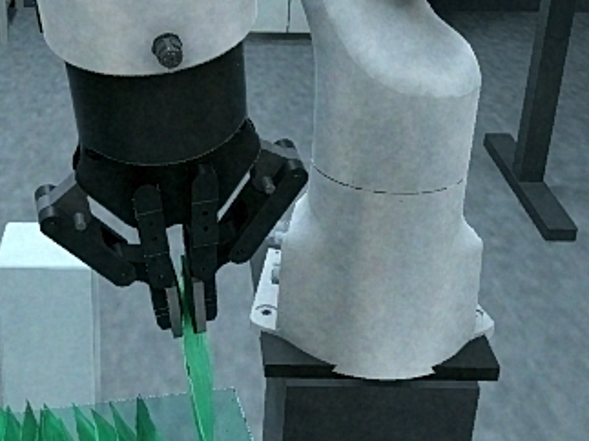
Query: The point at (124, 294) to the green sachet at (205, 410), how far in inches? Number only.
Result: 72.1
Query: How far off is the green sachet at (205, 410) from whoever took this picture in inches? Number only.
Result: 21.7
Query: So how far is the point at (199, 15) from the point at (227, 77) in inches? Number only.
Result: 1.6
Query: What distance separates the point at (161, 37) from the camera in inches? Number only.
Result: 16.4
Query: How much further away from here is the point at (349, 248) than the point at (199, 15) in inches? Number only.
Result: 15.0
